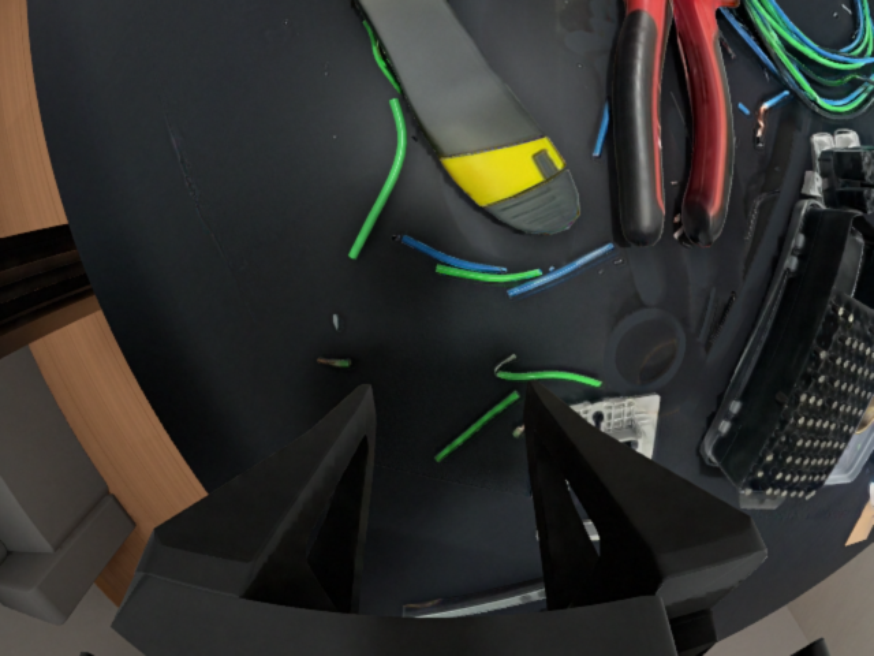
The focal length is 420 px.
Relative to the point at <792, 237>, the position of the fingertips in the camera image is lower.
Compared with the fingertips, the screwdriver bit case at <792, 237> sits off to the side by 18.0 cm to the right.
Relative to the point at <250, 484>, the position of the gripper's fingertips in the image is higher.
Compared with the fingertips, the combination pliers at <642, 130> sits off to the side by 7.5 cm to the right.
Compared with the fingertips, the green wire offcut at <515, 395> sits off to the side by 3.3 cm to the right.
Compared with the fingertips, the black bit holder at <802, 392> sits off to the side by 16.8 cm to the right.
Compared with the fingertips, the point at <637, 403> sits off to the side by 9.8 cm to the right.
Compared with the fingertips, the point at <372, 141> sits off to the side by 3.2 cm to the left.
